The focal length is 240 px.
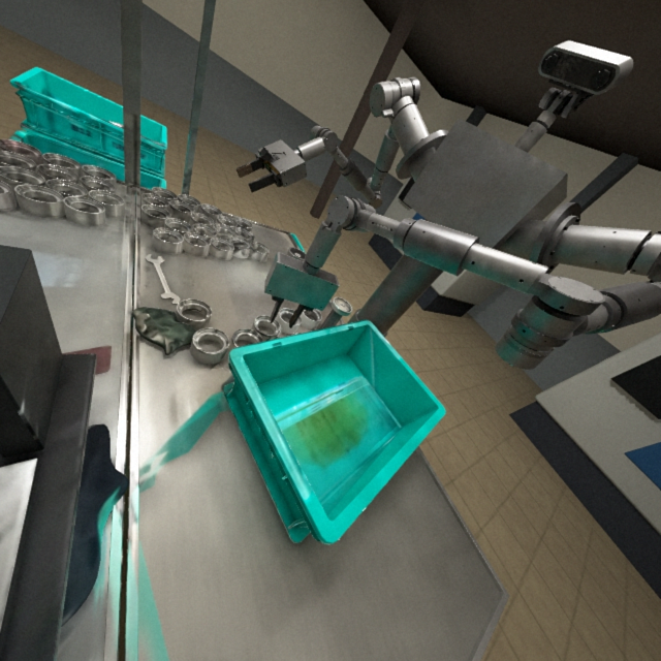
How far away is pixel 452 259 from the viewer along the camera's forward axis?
1.131ft

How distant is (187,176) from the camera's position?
849 millimetres

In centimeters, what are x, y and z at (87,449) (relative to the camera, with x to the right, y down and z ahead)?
(-34.0, 16.7, 33.2)

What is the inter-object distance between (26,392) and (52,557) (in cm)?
15.4

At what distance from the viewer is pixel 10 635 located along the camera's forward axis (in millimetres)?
187

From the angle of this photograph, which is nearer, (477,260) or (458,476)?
(477,260)

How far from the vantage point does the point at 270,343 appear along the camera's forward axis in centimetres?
46.4

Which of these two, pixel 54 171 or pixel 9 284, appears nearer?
pixel 9 284

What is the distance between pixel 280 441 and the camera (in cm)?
34.8

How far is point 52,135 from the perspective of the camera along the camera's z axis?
90.6cm

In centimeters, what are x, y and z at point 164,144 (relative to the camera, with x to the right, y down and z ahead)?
(-74.1, -83.3, 106.0)

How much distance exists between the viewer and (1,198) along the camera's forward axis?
50.9cm

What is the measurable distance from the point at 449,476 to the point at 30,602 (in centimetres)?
210.9

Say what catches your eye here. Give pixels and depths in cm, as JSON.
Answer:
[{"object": "turquoise crate", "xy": [334, 427], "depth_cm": 55.5}, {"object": "dark green cloth", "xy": [170, 333], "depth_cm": 49.6}]

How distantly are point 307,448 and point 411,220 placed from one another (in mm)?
473

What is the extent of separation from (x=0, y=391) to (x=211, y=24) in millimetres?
965

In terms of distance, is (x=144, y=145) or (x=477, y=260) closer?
(x=477, y=260)

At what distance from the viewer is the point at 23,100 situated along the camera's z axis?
83.1 cm
